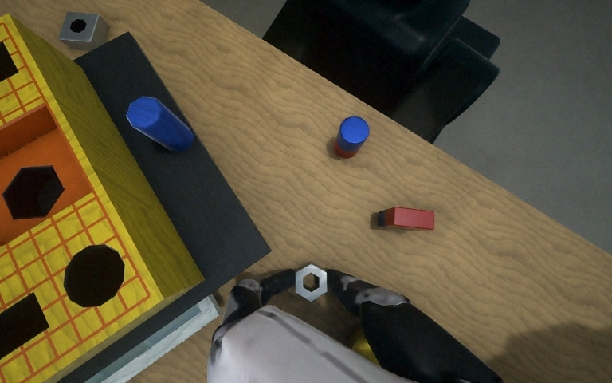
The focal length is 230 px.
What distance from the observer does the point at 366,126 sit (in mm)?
153

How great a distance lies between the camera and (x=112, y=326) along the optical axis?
0.08 m

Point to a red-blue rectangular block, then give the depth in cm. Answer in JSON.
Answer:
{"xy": [390, 215], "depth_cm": 14.9}

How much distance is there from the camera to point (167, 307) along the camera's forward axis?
0.12 meters

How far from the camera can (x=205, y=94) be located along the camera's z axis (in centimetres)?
19.1

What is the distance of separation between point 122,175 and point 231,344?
0.315 feet

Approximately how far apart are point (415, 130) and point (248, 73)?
0.31m

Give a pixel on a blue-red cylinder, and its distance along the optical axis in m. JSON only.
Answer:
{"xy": [358, 134], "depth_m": 0.152}

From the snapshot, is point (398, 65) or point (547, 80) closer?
point (398, 65)

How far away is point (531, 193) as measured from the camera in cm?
95.5

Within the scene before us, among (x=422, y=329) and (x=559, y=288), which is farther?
(x=559, y=288)

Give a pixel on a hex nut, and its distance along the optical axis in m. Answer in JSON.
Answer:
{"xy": [319, 290], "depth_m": 0.150}

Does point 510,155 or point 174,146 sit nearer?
point 174,146

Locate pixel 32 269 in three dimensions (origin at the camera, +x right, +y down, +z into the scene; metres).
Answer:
(-0.106, 0.030, 0.087)

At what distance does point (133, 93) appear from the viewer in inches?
5.53

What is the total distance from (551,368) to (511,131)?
1.20 meters

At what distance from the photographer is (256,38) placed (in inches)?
7.95

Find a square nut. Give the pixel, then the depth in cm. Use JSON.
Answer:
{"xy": [81, 28], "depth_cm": 19.6}

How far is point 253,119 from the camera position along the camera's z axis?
188 millimetres

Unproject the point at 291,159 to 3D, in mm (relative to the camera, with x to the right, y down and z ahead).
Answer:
(-12, -26, 182)

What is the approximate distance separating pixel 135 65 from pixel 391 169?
19.3 centimetres
